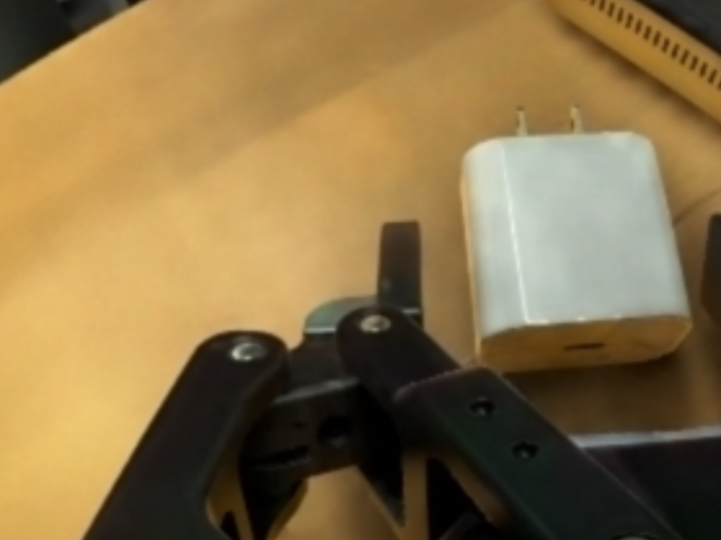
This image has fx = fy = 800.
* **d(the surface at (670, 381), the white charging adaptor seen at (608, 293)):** 0.033 m.
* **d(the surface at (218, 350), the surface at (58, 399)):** 0.080 m.
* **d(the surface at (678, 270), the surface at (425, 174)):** 0.066 m.
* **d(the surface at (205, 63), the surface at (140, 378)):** 0.088 m.
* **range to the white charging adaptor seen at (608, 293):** 0.144 m.
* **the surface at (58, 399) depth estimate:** 0.173 m.
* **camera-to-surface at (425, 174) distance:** 0.189 m.
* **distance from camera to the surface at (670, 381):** 0.162 m.
